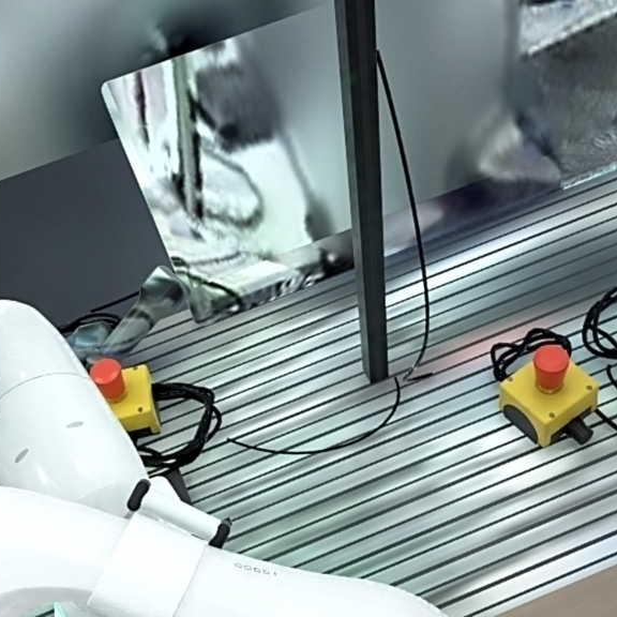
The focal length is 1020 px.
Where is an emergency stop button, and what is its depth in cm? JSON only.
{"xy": [565, 392], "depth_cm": 108.7}
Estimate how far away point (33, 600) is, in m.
0.422
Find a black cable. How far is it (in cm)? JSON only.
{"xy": [393, 115], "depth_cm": 82.0}
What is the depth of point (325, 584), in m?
0.437
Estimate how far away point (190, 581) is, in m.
0.421
